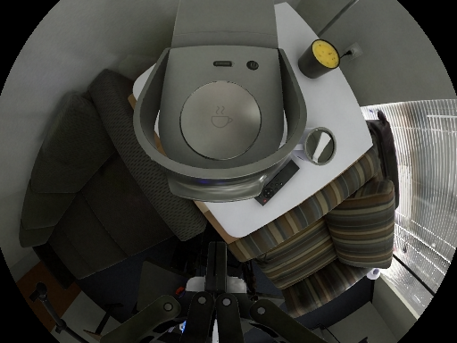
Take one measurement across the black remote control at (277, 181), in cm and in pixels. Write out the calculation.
Actual size ≈ 15.2 cm
Endpoints: (258, 201), (296, 163)
Size in the image = √((296 - 258)² + (201 - 163)²) = 54 px
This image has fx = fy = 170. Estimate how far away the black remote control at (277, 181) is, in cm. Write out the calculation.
Distance from the camera = focal length × actual size / size in the image = 170 × 15.2 / 54 = 47.9 cm
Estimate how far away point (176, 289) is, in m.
0.501
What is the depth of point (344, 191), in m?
0.520
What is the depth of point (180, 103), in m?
0.119
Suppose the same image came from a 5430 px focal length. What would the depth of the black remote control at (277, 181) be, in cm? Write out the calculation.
Distance from the camera = focal length × actual size / size in the image = 5430 × 15.2 / 54 = 1528.4 cm
